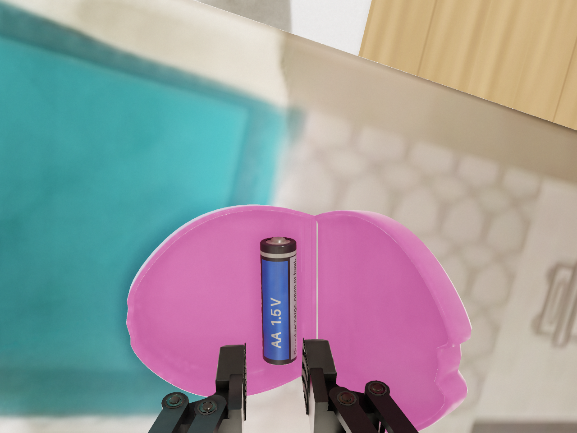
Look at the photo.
Is it more than 6 centimeters from the camera to pixel 240,425?
A. No
B. Yes

B.

What's the z-distance of pixel 495,12 from the camera?
A. 48.3 centimeters
B. 118.8 centimeters
C. 75.8 centimeters
D. 30.8 centimeters

B.

How far does the camera sit from pixel 510,85?
A. 124.6 centimeters
B. 83.6 centimeters

A.

How far is pixel 403,43 from where the picture was taken?
A. 111.4 centimeters
B. 239.4 centimeters

A.

Pixel 403,43 is how far from pixel 240,425?
A. 110.4 centimeters
B. 172.9 centimeters

A.

What's the distance between pixel 380,61 and pixel 495,12?
A. 16.2 centimeters
B. 33.6 centimeters

B.

How much distance separates the camera from pixel 380,61?
A. 208.4 centimeters
B. 110.2 centimeters

B.

What's the depth of pixel 367,376 in this frame?
A. 18.4 centimeters
B. 37.8 centimeters
C. 77.8 centimeters

A.

